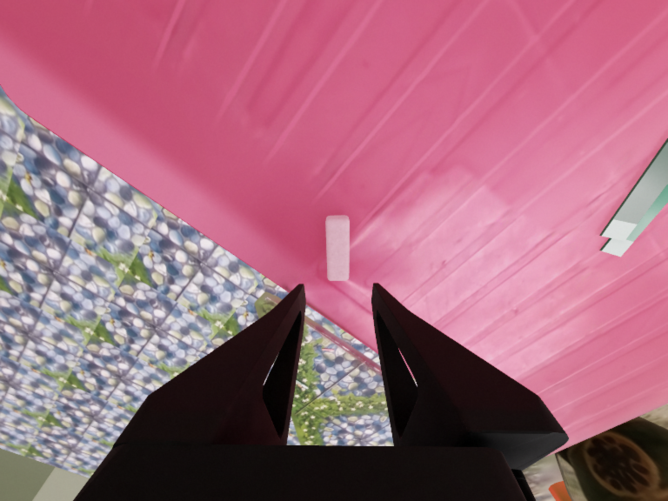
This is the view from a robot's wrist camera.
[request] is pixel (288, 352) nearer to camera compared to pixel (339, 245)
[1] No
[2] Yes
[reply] 2
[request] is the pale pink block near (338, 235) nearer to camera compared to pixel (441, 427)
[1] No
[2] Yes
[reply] 1
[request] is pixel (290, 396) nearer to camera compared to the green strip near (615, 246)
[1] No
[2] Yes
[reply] 2
